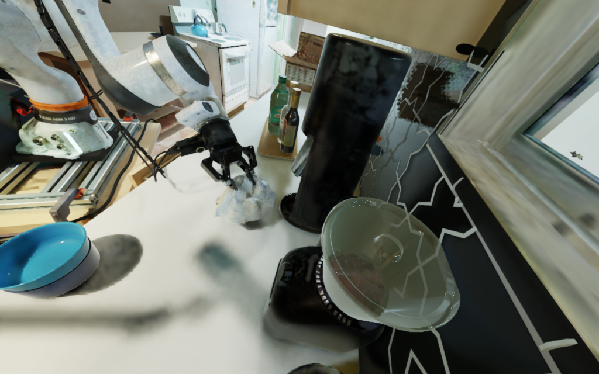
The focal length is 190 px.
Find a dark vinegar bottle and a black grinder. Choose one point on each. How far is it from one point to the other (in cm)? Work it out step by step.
Dark vinegar bottle: at (287, 146), depth: about 75.9 cm
Black grinder: at (416, 282), depth: about 19.6 cm
Gap in the image plane: about 31.2 cm
Depth gap = 75.9 - 19.6 = 56.3 cm
Total distance = sqrt(gap in the image plane^2 + depth gap^2) = sqrt(31.2^2 + 56.3^2) = 64.4 cm
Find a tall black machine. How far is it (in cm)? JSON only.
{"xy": [346, 97], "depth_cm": 29.3}
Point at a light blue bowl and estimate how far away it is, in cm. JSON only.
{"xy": [70, 243], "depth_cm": 35.9}
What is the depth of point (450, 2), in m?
0.27
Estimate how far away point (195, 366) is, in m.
0.30
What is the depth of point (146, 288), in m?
0.36
